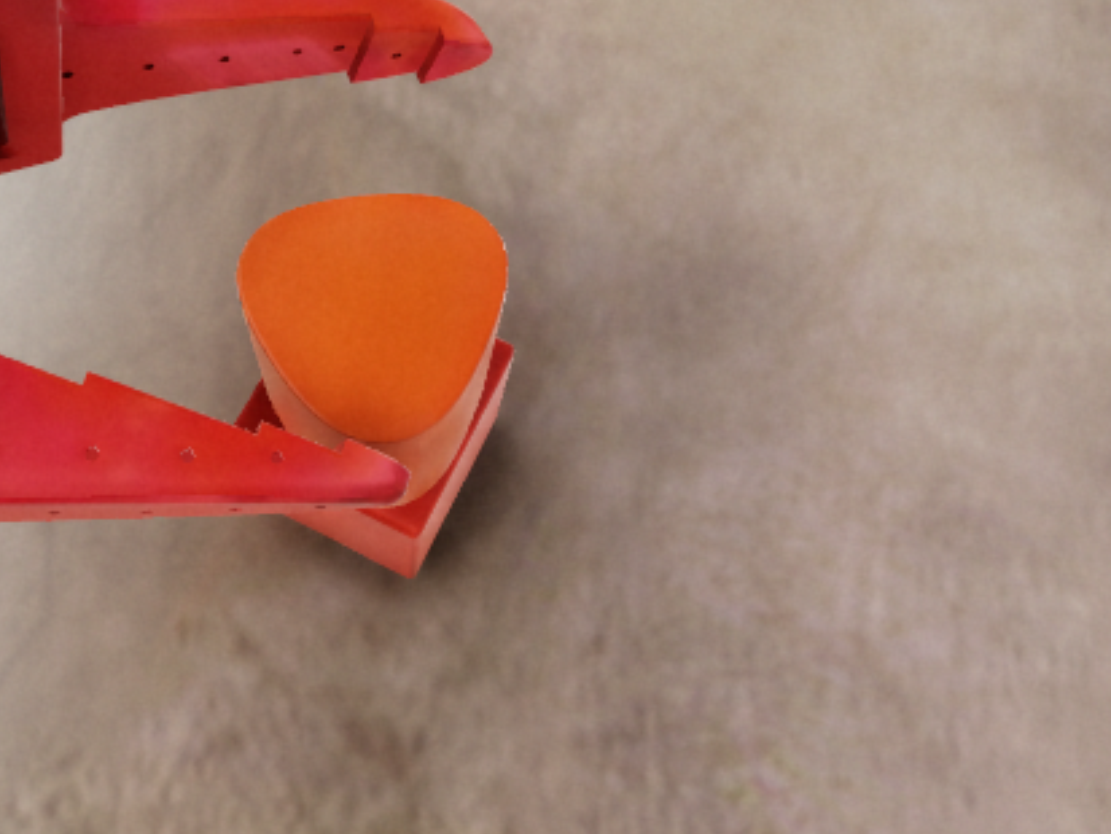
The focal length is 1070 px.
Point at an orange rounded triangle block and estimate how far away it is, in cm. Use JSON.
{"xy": [326, 305], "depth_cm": 14.4}
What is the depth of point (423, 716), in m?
0.20
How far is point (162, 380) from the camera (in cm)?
21.8
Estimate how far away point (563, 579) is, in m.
0.21
